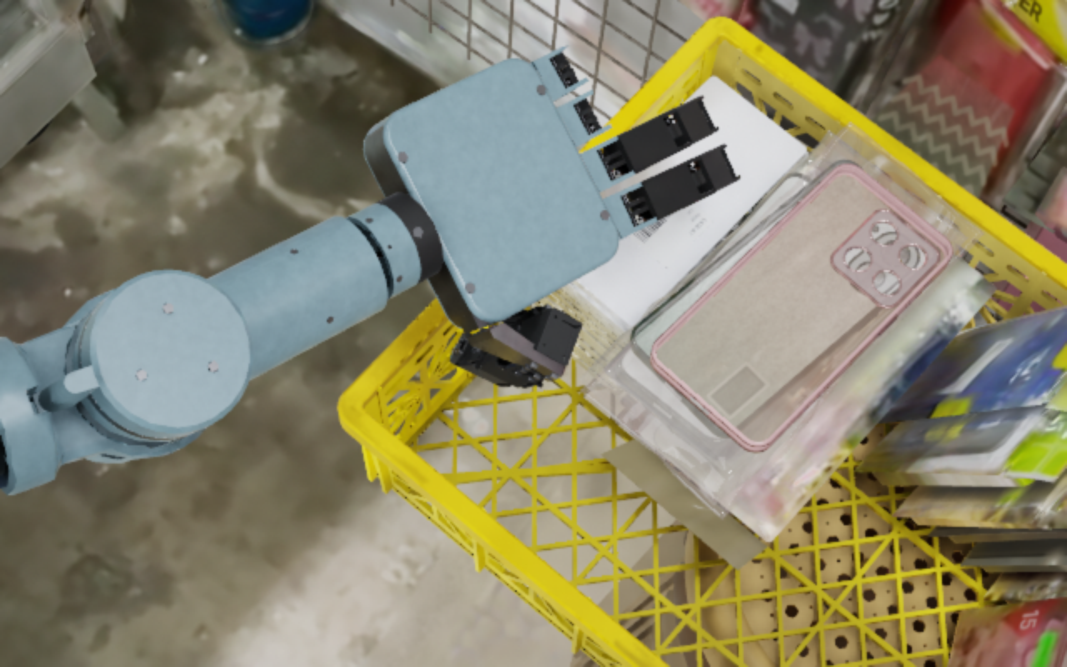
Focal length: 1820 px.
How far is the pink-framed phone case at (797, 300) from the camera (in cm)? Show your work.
Physical span ≈ 8.4 cm
Edge pixels: (747, 251), (856, 359)
Span in the image = sqrt((856 - 747)^2 + (359 - 251)^2) = 153 px
Distance = focal length * physical span / span in the image = 1820 * 8.4 / 153 = 99.9 cm
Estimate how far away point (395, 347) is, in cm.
98.6
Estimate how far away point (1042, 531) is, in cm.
95.9
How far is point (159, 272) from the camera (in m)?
0.690
